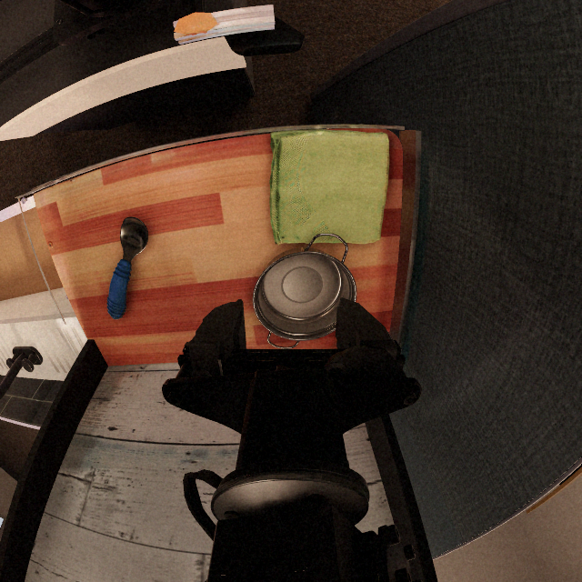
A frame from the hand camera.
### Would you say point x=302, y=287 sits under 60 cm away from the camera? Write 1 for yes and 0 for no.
1

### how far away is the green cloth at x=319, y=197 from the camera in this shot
Roughly 24.1 cm

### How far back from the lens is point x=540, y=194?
Roughly 12.3 cm

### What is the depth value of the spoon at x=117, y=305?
Roughly 27.8 cm

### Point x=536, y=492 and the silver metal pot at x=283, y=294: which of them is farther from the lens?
The silver metal pot at x=283, y=294

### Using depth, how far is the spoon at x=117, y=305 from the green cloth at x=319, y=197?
Roughly 23.9 cm

